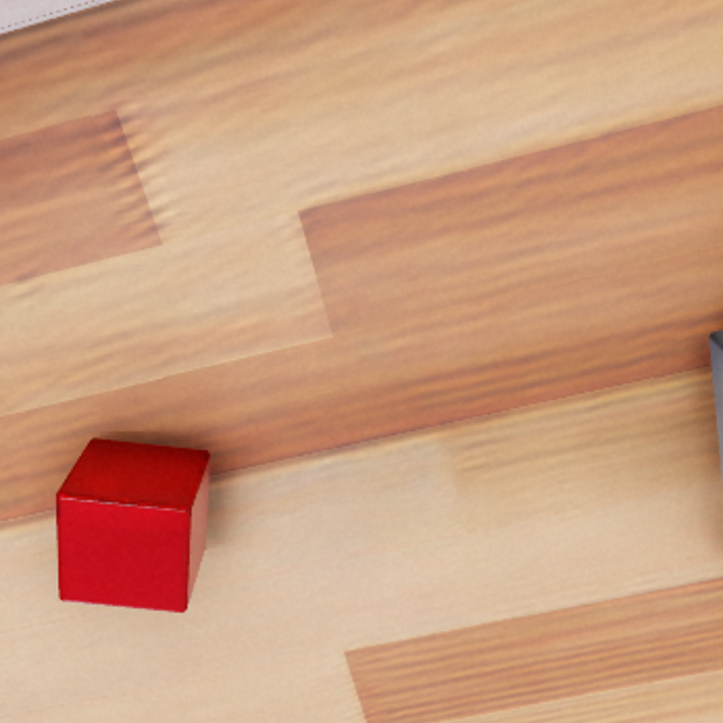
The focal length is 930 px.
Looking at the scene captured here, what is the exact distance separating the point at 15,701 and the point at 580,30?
228 millimetres

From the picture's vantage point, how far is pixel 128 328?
22.1cm

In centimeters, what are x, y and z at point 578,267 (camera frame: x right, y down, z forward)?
(4.9, -2.1, 21.5)

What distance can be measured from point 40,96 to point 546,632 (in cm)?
18.2

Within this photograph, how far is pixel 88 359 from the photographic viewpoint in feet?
0.736

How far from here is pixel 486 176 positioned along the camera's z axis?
208 mm

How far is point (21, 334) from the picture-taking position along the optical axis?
22.2 centimetres

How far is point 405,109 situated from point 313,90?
20 mm

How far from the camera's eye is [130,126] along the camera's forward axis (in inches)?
8.09

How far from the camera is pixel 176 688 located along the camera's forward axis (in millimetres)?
259

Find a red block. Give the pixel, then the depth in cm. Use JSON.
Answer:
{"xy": [117, 501], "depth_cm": 20.4}

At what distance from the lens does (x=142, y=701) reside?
26.1 centimetres

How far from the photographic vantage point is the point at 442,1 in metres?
0.196

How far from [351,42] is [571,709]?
0.614 ft

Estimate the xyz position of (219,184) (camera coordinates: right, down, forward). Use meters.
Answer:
(-0.031, -0.038, 0.210)

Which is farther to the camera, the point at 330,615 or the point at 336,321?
the point at 330,615
